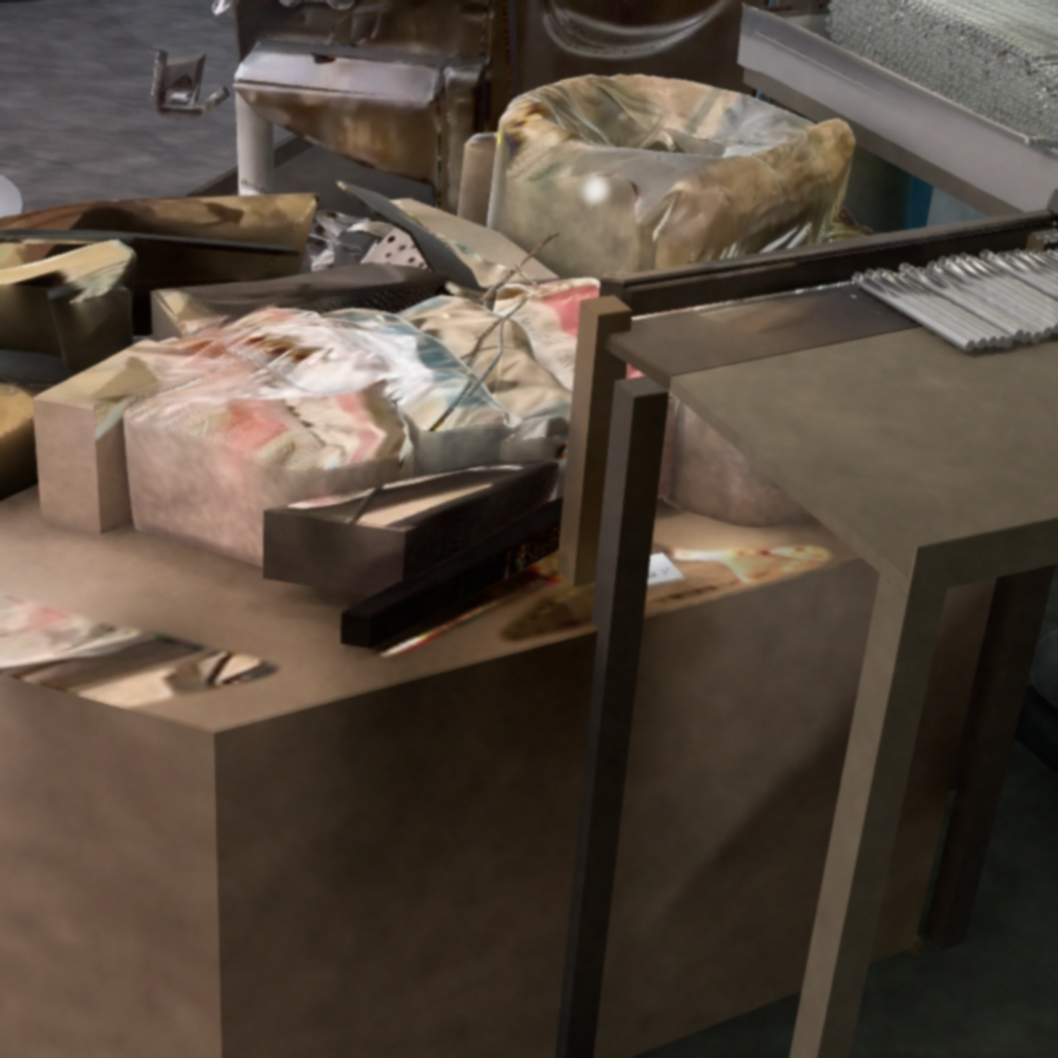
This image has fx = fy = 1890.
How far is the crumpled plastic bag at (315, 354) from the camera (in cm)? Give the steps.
Real span ≈ 15.8 cm
Endpoints: (224, 344), (406, 365)
Span in pixels = √((406 − 224)² + (365 − 344)²) = 183 px
Distance from the camera = focal length × real span / span in pixels = 1890 × 15.8 / 183 = 163.2 cm
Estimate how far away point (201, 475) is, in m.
1.533
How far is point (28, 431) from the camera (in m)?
1.612
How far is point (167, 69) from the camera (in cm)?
304.5
